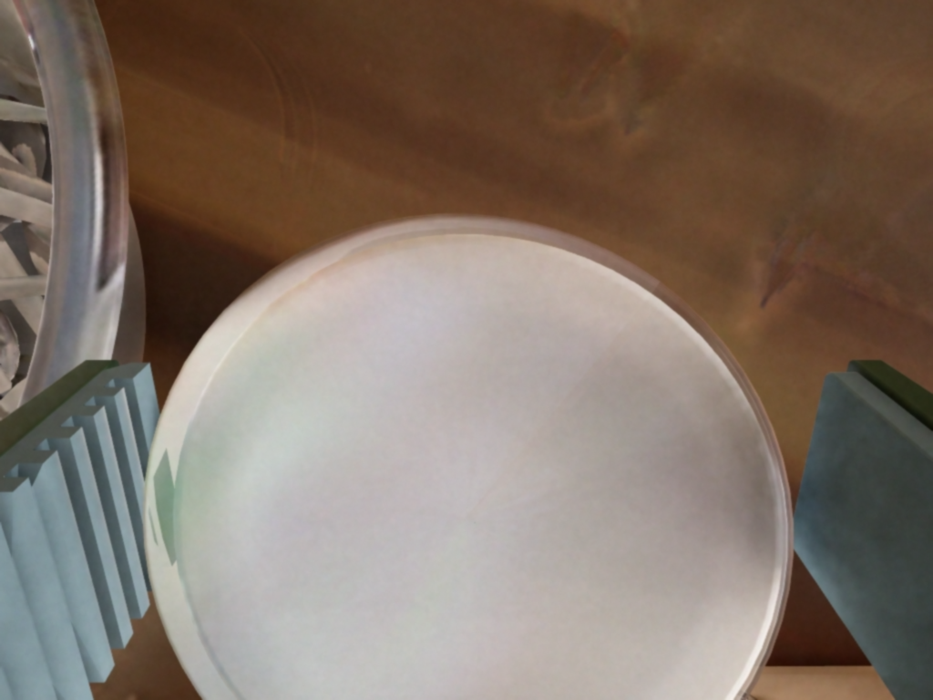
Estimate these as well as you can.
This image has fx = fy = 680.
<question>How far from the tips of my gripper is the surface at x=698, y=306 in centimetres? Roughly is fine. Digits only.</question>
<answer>21</answer>
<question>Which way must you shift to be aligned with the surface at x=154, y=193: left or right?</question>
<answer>left</answer>
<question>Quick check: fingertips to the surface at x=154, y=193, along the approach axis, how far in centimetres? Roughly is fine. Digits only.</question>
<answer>20</answer>
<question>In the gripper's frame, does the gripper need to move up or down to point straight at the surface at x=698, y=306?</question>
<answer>down</answer>
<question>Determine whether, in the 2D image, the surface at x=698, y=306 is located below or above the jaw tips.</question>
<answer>above</answer>
